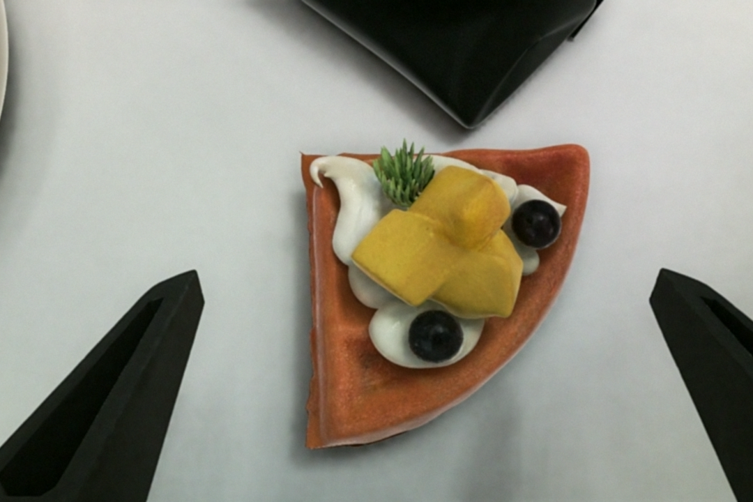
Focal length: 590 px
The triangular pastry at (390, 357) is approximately 6.8 centimeters in width.
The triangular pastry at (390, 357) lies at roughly 14.9 centimeters from the camera.
